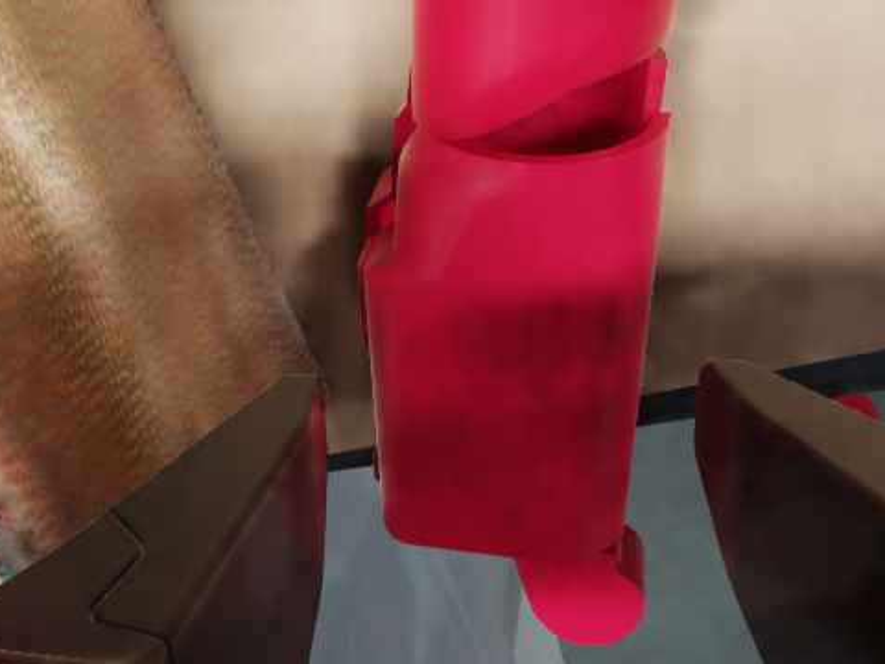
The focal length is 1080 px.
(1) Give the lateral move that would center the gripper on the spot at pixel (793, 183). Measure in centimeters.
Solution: right by 4 centimeters
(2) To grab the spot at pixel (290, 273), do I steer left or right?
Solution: left
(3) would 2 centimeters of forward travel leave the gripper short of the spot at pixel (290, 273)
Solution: yes
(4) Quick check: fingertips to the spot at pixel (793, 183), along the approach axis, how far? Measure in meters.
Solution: 0.03 meters
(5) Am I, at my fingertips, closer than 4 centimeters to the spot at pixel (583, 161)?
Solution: yes
